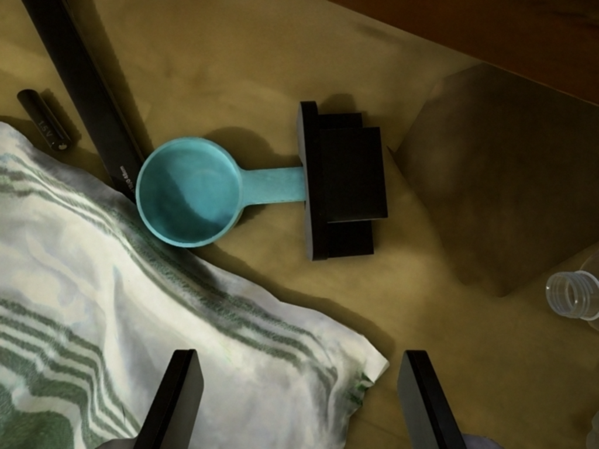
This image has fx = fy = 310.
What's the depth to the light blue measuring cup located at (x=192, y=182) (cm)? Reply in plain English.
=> It's roughly 23.3 cm from the lens.
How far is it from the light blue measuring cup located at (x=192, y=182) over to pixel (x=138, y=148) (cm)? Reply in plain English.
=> Close to 4.8 cm.
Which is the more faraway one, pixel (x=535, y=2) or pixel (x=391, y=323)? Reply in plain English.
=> Pixel (x=391, y=323), it's more distant.
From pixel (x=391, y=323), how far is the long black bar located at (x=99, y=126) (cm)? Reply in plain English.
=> About 25.3 cm.
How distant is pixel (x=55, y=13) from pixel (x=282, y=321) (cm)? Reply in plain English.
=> Around 27.2 cm, point to point.
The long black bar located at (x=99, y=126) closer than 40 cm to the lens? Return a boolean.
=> True
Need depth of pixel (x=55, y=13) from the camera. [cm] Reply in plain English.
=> 22.6 cm, roughly.
